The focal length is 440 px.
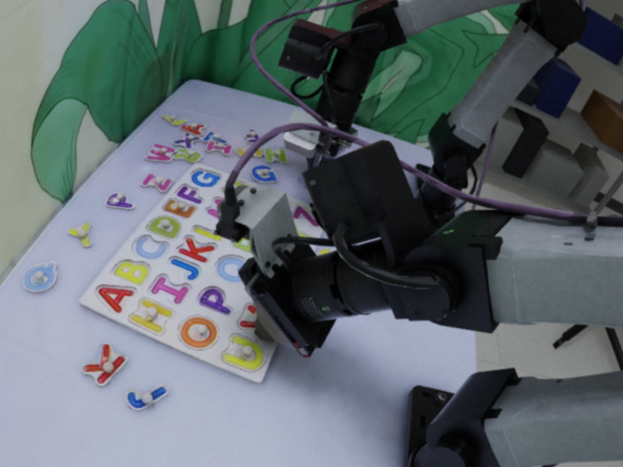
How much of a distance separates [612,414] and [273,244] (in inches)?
10.45

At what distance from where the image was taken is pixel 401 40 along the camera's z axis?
51.4 centimetres

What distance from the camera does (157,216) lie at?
1.847ft

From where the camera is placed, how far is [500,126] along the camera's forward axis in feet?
6.918

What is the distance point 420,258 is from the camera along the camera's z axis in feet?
0.873

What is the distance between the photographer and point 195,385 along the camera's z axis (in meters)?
0.418

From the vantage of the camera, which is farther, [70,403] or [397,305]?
[70,403]

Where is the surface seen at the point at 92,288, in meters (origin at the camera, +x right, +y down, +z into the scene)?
(-0.254, 0.061, 0.459)

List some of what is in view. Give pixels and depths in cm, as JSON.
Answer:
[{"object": "alphabet board", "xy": [142, 268], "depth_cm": 50.1}]

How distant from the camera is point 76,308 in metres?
0.442

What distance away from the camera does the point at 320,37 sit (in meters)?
0.535

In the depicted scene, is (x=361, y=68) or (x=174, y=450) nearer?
(x=174, y=450)

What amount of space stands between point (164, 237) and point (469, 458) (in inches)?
17.04

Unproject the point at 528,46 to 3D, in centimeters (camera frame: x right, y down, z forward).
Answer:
(28.6, -25.1, 49.7)

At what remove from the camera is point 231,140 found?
73.7cm

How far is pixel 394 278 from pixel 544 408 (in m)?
0.146

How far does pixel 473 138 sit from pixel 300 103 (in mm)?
276
